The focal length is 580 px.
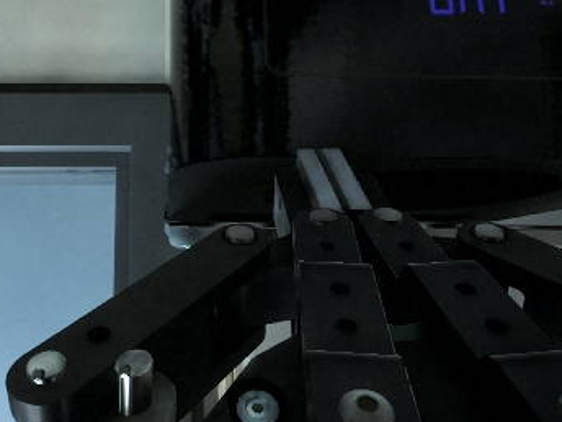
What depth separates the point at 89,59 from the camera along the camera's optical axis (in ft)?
1.71

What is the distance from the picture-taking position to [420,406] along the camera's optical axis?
0.09 metres

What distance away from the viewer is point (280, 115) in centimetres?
17.1

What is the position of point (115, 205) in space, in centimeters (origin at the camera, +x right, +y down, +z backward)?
(-15.0, -0.5, -50.5)

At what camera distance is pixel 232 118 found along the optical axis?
6.71 inches

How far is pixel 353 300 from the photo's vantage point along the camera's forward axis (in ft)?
0.31

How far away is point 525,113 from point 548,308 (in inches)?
3.52

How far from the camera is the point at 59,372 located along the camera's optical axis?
0.268ft

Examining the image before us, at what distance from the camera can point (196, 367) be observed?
107 millimetres

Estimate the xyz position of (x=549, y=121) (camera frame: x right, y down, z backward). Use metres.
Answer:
(0.079, -0.028, -0.188)

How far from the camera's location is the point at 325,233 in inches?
4.77

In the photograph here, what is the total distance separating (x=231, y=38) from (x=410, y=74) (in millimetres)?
55

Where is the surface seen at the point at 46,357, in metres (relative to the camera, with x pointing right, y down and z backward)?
(-0.035, 0.022, -0.083)

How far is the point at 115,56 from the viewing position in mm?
525

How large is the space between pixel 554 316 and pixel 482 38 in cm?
10.3
